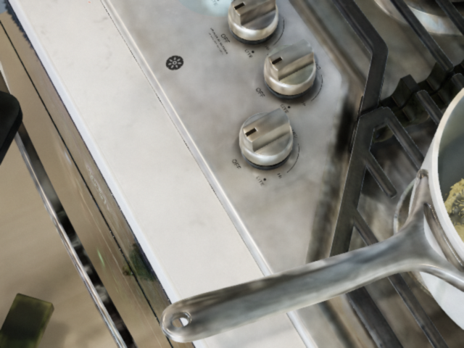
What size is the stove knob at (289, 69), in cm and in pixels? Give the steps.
Actual span ≈ 4.3 cm
Opposite edges: (264, 76), (315, 62)
Span in pixels = sqrt((315 - 264)^2 + (76 - 62)^2) = 53 px
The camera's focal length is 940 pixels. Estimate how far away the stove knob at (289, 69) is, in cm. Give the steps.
Depth = focal length * actual span / span in pixels = 940 * 4.3 / 53 = 76.3 cm
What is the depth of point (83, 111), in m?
0.792
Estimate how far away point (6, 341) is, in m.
1.572
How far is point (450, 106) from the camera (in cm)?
62.2
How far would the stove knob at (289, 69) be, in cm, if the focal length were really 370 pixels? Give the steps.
Depth = focal length * actual span / span in pixels = 370 * 4.3 / 53 = 30.0 cm
